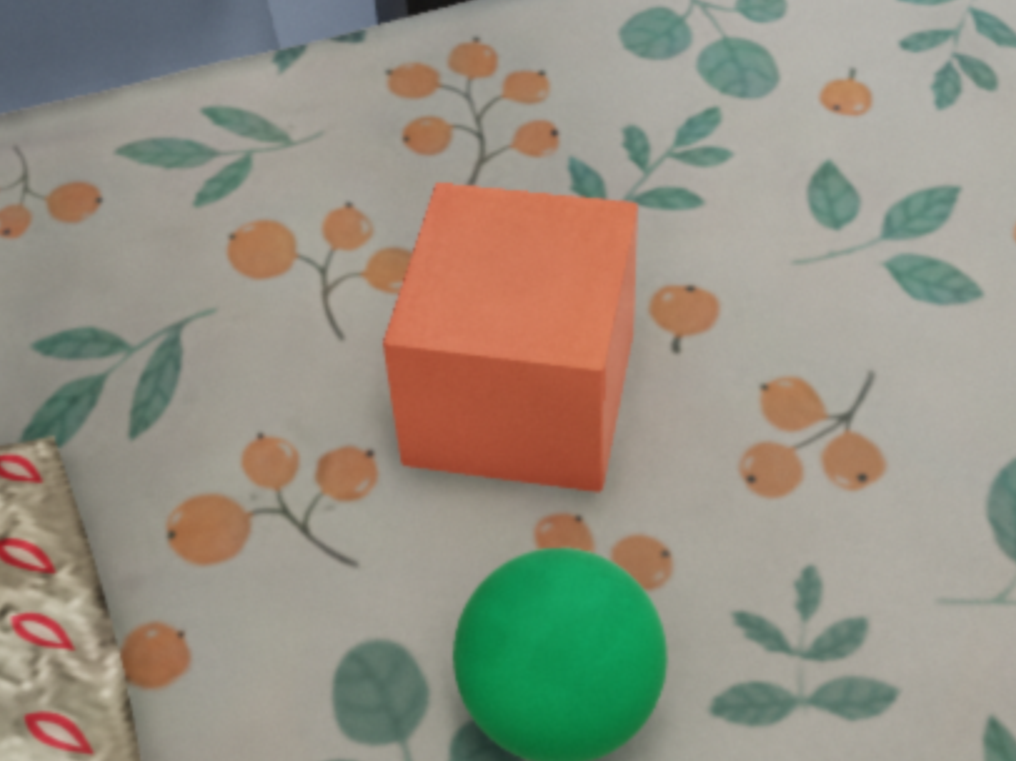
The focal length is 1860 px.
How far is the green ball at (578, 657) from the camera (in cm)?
53.6
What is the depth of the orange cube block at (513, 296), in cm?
61.6
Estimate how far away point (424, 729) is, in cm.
56.5
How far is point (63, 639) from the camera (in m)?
0.582
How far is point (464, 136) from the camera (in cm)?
72.6
